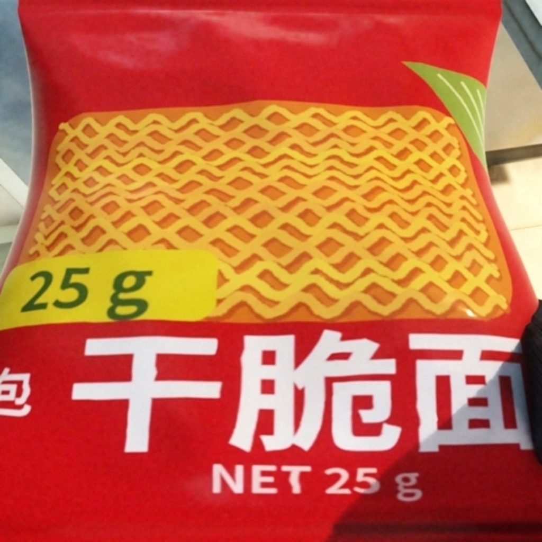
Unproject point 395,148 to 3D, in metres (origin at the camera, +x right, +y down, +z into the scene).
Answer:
(0.019, -0.019, 0.075)

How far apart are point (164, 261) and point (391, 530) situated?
4.6 cm

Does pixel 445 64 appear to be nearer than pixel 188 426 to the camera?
No

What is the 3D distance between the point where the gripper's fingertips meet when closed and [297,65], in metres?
0.043

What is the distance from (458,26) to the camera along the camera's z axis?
0.295 ft

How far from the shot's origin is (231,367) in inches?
2.49

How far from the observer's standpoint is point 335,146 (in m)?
0.074

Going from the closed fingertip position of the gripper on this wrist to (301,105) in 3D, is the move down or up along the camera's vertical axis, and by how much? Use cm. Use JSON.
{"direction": "up", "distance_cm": 3.4}

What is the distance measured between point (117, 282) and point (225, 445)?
0.026m

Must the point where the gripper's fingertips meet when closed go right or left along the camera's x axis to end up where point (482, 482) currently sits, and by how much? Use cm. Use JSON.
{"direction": "right", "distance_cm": 2.9}

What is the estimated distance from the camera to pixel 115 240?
0.217 feet

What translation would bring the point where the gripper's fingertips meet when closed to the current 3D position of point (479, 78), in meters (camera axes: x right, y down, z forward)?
(0.039, -0.042, 0.009)

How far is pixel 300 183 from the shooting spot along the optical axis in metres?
0.070

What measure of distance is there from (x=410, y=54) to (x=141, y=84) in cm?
4.7

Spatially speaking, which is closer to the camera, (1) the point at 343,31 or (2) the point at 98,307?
(2) the point at 98,307

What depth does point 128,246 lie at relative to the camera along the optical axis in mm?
66

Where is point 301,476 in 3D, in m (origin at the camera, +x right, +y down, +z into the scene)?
(0.004, 0.027, 0.063)

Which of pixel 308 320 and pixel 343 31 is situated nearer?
pixel 308 320

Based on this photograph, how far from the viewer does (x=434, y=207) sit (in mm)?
70

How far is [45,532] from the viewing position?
6.1 cm

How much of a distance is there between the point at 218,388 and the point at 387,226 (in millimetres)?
32

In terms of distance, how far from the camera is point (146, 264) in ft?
0.212

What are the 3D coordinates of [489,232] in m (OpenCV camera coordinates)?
(0.032, -0.006, 0.070)

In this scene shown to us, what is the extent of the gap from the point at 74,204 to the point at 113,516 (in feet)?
0.142

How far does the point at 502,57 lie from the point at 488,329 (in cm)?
96.8
